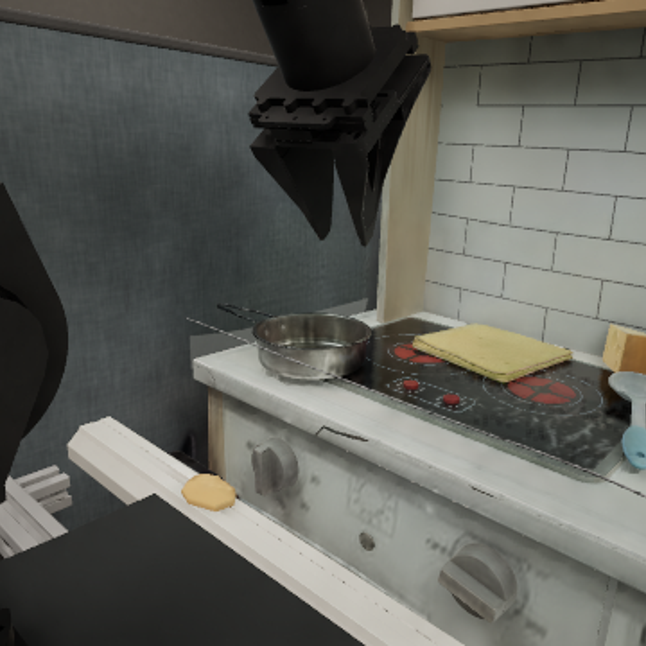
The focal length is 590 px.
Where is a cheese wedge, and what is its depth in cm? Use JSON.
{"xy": [623, 352], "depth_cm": 49.2}
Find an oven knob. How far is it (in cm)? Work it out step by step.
Position in the image: (275, 462)
Edges: (271, 436), (278, 491)
Apparent size = √((278 - 271)² + (491 - 436)²) = 55 px
Actual size ≈ 4.2 cm
Distance = focal length × actual size / apparent size = 590 × 4.2 / 55 = 45.1 cm
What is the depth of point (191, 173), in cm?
55.6
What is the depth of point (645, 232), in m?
0.514
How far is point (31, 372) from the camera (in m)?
0.163
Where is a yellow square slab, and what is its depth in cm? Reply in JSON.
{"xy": [488, 347], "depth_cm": 53.7}
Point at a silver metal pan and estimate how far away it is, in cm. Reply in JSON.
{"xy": [340, 349], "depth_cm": 45.8}
